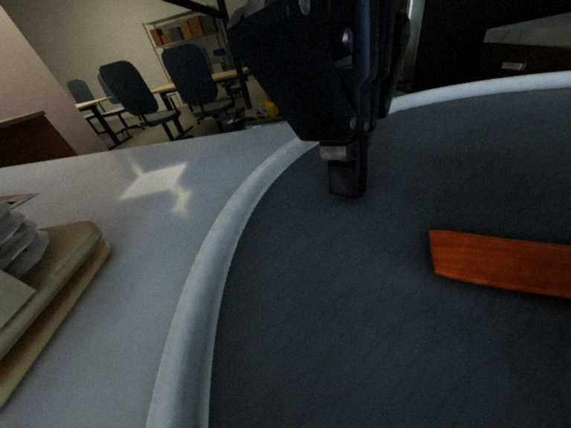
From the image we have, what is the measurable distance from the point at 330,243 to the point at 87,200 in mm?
315

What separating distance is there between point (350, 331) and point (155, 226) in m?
0.188

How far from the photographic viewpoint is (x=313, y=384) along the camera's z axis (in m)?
0.071

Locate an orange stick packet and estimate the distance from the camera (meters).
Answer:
(502, 255), 0.087 meters

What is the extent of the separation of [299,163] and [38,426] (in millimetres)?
211

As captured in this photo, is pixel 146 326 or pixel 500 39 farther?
pixel 500 39

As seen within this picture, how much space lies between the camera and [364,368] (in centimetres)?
7.1

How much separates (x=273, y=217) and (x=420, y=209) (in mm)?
88

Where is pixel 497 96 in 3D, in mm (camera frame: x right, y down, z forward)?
(230, -128, 229)

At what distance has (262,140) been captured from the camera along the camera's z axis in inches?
12.48

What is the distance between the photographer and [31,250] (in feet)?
0.437

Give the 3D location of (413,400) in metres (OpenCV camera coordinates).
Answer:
(0.038, 0.056, 0.063)

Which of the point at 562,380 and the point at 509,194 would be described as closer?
the point at 562,380

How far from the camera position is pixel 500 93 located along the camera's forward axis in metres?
0.234

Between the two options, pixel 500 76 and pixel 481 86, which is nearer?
pixel 481 86

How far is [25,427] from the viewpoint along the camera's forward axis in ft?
0.308

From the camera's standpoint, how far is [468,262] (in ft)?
0.286

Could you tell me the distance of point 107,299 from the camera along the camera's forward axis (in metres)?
0.140
